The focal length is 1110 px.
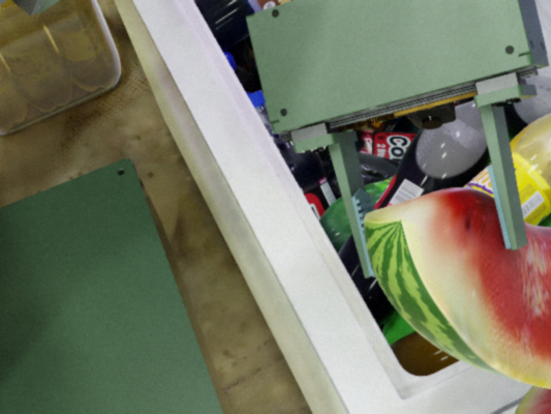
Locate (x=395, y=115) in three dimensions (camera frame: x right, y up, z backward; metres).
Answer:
(0.068, 0.052, -0.629)

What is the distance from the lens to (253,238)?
1.102 m

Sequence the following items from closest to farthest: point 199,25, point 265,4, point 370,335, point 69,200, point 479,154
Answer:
1. point 370,335
2. point 199,25
3. point 479,154
4. point 265,4
5. point 69,200

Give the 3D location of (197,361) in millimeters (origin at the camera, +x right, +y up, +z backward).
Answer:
(-106, -210, -1505)

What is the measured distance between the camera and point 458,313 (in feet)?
1.834

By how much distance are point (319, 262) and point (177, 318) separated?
0.581 metres

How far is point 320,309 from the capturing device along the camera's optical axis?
3.201 feet

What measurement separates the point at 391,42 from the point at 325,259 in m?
0.446

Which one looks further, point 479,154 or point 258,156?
point 479,154

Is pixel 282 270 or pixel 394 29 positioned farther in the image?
pixel 282 270

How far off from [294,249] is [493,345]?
436 mm

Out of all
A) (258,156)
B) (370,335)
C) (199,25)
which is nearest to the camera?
(370,335)

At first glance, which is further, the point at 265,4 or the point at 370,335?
the point at 265,4

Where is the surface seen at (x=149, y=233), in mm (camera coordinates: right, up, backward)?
(-185, -39, -1617)

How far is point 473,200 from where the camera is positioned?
58.3 centimetres

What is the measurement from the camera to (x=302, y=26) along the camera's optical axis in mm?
625

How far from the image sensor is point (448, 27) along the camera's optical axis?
1.932 feet

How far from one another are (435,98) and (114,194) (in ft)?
3.636

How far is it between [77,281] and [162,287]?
0.425 feet

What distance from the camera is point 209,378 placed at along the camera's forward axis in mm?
1491

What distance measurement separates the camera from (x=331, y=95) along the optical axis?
0.621 meters

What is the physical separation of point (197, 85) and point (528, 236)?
54.8 centimetres

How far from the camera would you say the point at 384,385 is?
933 mm
